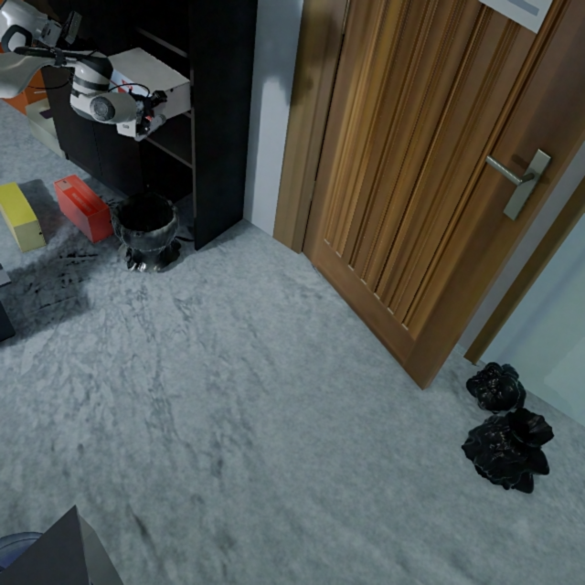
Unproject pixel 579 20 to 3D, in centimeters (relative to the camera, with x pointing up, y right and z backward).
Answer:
(58.8, 61.9, -113.7)

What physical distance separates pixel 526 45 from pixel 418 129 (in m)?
0.430

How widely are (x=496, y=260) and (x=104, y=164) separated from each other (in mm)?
1860

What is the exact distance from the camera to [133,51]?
1939 mm

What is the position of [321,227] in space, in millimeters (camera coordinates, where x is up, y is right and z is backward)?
(288, 127, -2318)

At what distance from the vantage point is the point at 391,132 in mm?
1750

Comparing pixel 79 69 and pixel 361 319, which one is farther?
pixel 361 319

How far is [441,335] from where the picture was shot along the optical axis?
1.900m

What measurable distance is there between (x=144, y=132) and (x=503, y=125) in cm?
107.4

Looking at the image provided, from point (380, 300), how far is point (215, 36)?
1152 mm

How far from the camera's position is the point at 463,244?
1.650 meters

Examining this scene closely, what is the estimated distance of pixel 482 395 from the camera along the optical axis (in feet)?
6.813

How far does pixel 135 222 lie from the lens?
7.830ft

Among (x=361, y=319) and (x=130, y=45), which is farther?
(x=361, y=319)

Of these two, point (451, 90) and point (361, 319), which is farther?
point (361, 319)

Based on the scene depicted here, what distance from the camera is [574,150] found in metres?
1.265

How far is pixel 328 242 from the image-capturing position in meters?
2.316
